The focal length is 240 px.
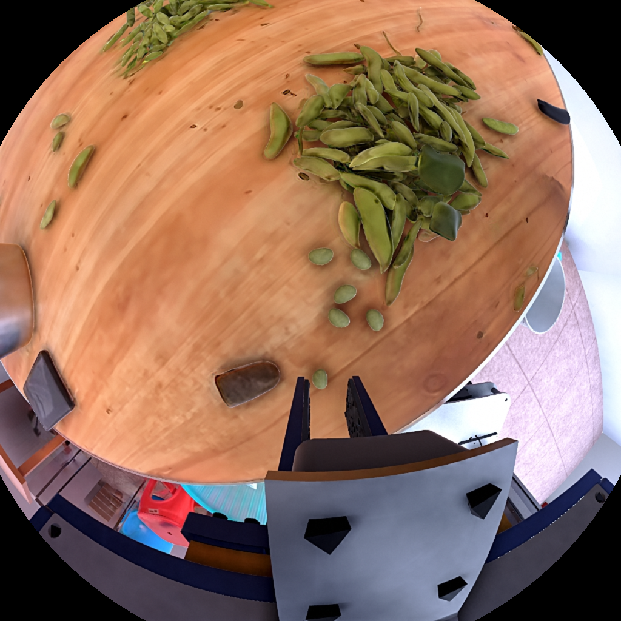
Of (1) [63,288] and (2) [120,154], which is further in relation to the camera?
(1) [63,288]

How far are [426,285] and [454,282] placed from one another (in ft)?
0.07

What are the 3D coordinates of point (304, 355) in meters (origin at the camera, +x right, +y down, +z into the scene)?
(-0.004, 0.028, 0.149)

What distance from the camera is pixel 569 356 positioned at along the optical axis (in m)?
0.95

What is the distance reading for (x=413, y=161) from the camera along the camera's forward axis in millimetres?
96

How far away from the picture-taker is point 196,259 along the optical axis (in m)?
0.14

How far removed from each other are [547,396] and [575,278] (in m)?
0.81

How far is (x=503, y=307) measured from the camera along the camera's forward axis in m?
0.14

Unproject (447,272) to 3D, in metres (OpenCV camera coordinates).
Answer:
(0.089, -0.025, 0.139)

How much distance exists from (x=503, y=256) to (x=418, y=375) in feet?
0.36

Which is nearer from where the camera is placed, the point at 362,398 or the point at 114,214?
the point at 362,398

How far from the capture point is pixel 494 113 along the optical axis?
0.11 m

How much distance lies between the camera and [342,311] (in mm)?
144

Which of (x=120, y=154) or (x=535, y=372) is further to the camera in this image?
(x=535, y=372)

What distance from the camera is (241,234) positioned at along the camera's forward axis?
0.443ft

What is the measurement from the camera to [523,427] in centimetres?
104.9

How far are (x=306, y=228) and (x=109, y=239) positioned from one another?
5.92 inches
